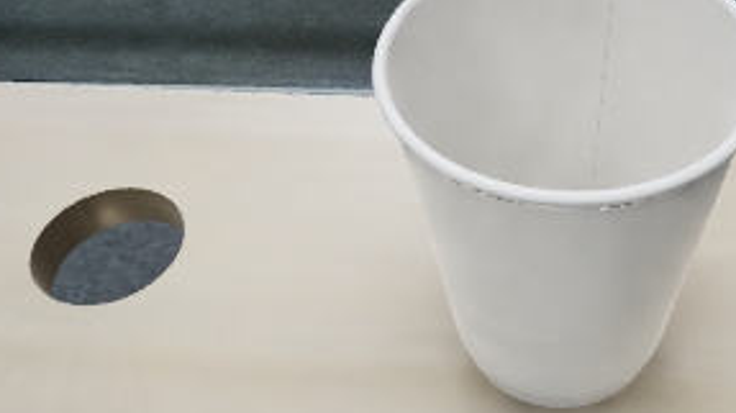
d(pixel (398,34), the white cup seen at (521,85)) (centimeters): 5
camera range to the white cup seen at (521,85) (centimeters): 26
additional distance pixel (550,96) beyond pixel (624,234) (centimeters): 7
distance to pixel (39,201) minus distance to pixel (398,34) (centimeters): 13
